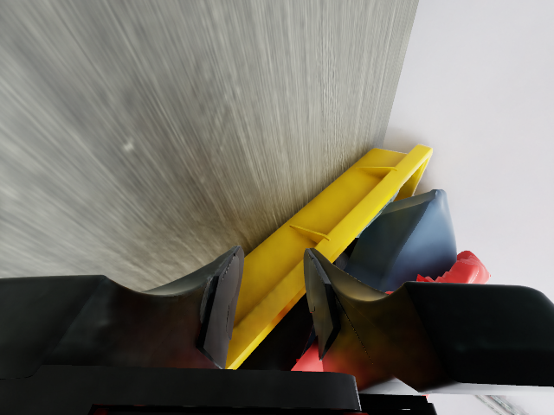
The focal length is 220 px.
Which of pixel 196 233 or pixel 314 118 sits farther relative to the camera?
pixel 314 118

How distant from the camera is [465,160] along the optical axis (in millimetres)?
251

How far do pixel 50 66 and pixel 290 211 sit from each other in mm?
179

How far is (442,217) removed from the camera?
20.5 cm

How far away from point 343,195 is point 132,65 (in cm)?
19.8

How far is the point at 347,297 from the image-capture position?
0.204 ft

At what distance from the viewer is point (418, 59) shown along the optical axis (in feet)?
0.741

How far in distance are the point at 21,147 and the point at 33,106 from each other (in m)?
0.014

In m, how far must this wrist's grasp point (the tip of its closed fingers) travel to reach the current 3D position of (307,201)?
0.103

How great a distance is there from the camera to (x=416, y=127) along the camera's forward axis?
0.267 meters

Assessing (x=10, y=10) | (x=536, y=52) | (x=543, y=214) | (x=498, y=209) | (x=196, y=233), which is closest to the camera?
(x=10, y=10)

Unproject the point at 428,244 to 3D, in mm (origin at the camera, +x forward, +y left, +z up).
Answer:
(200, -137, -33)

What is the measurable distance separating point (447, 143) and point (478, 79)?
67 millimetres

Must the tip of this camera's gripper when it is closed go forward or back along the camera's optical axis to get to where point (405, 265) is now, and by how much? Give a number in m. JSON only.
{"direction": "forward", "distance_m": 0.057}

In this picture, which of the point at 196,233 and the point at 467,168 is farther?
the point at 467,168

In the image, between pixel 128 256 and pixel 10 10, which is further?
pixel 128 256

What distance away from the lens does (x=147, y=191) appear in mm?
110

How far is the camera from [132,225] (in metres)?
0.113

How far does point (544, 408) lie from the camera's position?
39.7cm

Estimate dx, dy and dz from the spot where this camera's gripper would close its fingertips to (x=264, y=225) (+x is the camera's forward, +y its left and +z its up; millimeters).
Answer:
(56, 11, 8)

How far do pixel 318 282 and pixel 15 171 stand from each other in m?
0.117

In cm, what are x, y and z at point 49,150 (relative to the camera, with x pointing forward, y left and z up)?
(7.8, 8.0, 2.0)

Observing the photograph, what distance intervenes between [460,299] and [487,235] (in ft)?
1.151

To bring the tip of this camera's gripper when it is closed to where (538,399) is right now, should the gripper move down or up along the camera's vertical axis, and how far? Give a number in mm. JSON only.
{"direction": "down", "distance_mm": 316}

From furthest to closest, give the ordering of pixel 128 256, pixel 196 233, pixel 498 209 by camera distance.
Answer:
1. pixel 498 209
2. pixel 196 233
3. pixel 128 256

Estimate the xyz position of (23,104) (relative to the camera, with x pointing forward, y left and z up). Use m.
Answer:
(0.069, 0.079, 0.032)

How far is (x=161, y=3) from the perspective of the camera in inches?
3.17
